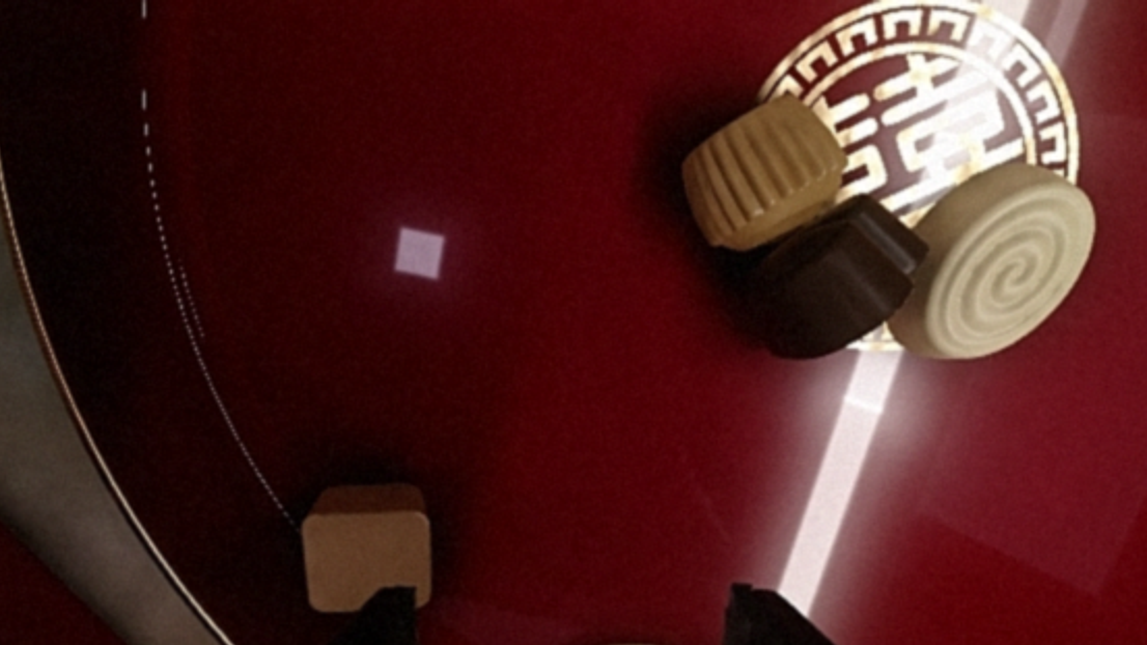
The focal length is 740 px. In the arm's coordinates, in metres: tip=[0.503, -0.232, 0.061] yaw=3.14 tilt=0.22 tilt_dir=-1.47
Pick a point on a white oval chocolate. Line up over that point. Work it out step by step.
White oval chocolate: at (1019, 260)
Where the gripper would land: (573, 426)
Error right in the picture ≈ 0.075 m
Error up in the picture ≈ 0.036 m
Picture right, in the arm's axes = (cos(yaw), sin(yaw)) = (cos(3.14), sin(3.14)) = (-1.000, 0.002)
Picture up, in the arm's axes = (-sin(yaw), cos(yaw)) = (-0.002, -1.000)
Move = error right × picture right + error up × picture up = 0.075 × (-1.000, 0.002) + 0.036 × (-0.002, -1.000) = (-0.075, -0.036) m
New position = tip + move = (0.503, -0.232) + (-0.075, -0.036) = (0.428, -0.268) m
Length of the move = √((-0.075)² + (-0.036)²) = 0.083 m
Lined up to begin with (within 0.02 m)? 0.083 ≥ 0.02, so no
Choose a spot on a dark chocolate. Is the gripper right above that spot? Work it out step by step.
Dark chocolate: at (789, 310)
Where the gripper would land: (573, 426)
Error right in the picture ≈ 0.034 m
Error up in the picture ≈ 0.030 m
Picture right, in the arm's axes = (cos(yaw), sin(yaw)) = (cos(3.14), sin(3.14)) = (-1.000, 0.002)
Picture up, in the arm's axes = (-sin(yaw), cos(yaw)) = (-0.002, -1.000)
Move = error right × picture right + error up × picture up = 0.034 × (-1.000, 0.002) + 0.030 × (-0.002, -1.000) = (-0.034, -0.030) m
New position = tip + move = (0.503, -0.232) + (-0.034, -0.030) = (0.469, -0.262) m
Length of the move = √((-0.034)² + (-0.030)²) = 0.045 m
Lined up (within 0.02 m)? 0.045 ≥ 0.02, so no
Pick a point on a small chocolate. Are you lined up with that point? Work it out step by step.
Small chocolate: at (395, 546)
Where the gripper would land: (573, 426)
Error right in the picture ≈ -0.035 m
Error up in the picture ≈ -0.019 m
Picture right, in the arm's axes = (cos(yaw), sin(yaw)) = (cos(3.14), sin(3.14)) = (-1.000, 0.002)
Picture up, in the arm's axes = (-sin(yaw), cos(yaw)) = (-0.002, -1.000)
Move = error right × picture right + error up × picture up = -0.035 × (-1.000, 0.002) + (-0.019) × (-0.002, -1.000) = (0.035, 0.019) m
New position = tip + move = (0.503, -0.232) + (0.035, 0.019) = (0.538, -0.213) m
Length of the move = √(0.035² + 0.019²) = 0.040 m
Lined up (within 0.02 m)? 0.040 ≥ 0.02, so no
